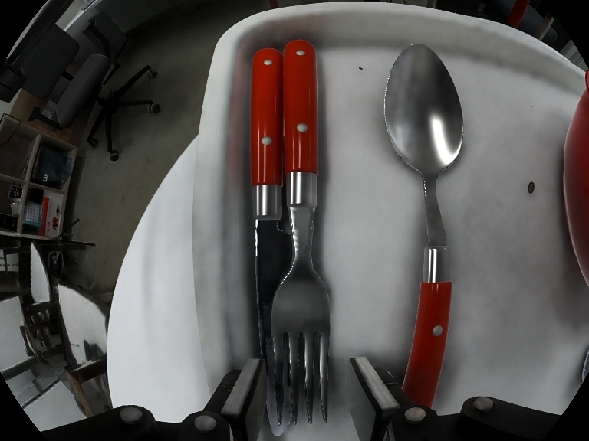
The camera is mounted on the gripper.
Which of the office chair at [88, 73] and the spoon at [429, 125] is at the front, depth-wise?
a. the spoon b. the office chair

a. the spoon

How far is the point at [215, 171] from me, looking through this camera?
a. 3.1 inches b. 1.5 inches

a. 3.1 inches

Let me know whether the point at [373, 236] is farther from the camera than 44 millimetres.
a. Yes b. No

a. Yes

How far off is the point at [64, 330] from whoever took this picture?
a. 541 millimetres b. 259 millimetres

a. 541 millimetres

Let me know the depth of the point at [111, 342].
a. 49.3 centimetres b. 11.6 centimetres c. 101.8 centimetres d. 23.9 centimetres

b. 11.6 centimetres

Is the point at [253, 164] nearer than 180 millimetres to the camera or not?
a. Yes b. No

a. Yes

